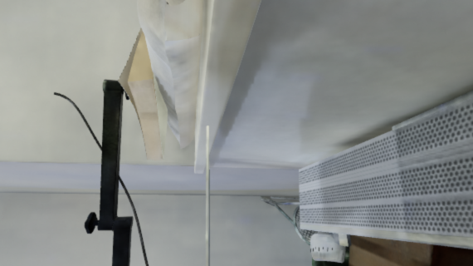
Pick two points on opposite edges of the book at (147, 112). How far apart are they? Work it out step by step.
Physical span ≈ 15.6 cm
Edges: (130, 54), (162, 160)
Span in the image = √((162 - 130)² + (160 - 54)²) = 111 px
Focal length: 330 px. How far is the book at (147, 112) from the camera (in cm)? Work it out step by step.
Distance = focal length · physical span / span in the image = 330 · 15.6 / 111 = 46.4 cm
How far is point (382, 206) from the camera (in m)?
0.36
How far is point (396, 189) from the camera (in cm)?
33.7
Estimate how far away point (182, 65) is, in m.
0.30
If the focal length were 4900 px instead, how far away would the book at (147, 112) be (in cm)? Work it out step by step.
Distance = focal length · physical span / span in the image = 4900 · 15.6 / 111 = 688.6 cm
